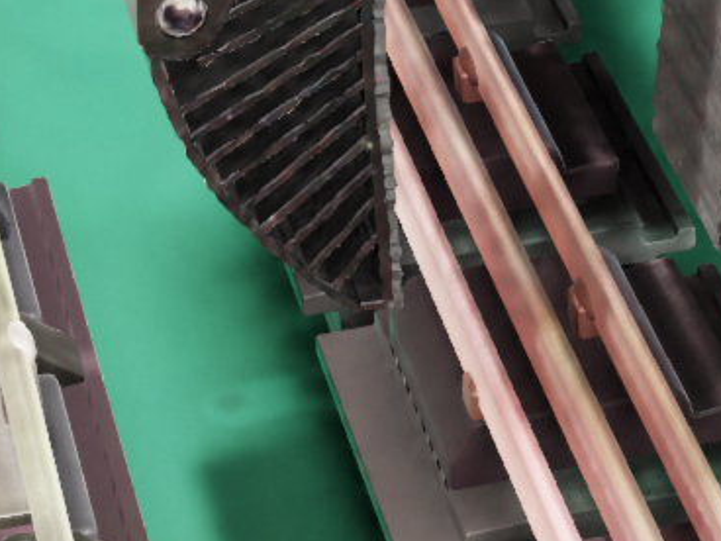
Along the viewing direction, how far away is the spot at [322, 155]? Use a full sentence. Looking through the camera, the spot at [322, 155] is about 34.2 cm away.
Along the viewing direction, how far away is the spot at [292, 383]? Use a full sentence. Looking through the camera, the spot at [292, 383] is about 41.4 cm away.
Along the viewing direction, how far away is the spot at [588, 267]? Use a full sentence. Looking through the camera, the spot at [588, 267] is about 37.5 cm away.
Along the viewing direction, how far away is the spot at [324, 157]? Use a full sentence. Looking through the camera, the spot at [324, 157] is about 34.1 cm away.
Along the viewing direction, how far away is the spot at [441, 97]? Use a full sentence. Looking through the camera, the spot at [441, 97] is about 40.3 cm away.
Along the viewing direction, how far away is the spot at [343, 226]? Use a full sentence. Looking through the camera, the spot at [343, 226] is about 34.5 cm away.
Less than 97 cm between the lens and the spot at [147, 420]? Return a boolean. True
how far the spot at [441, 97] from the spot at [343, 226]
Use a full sentence. The vector from the spot at [441, 97] to the spot at [343, 226] has a length of 6.2 cm.
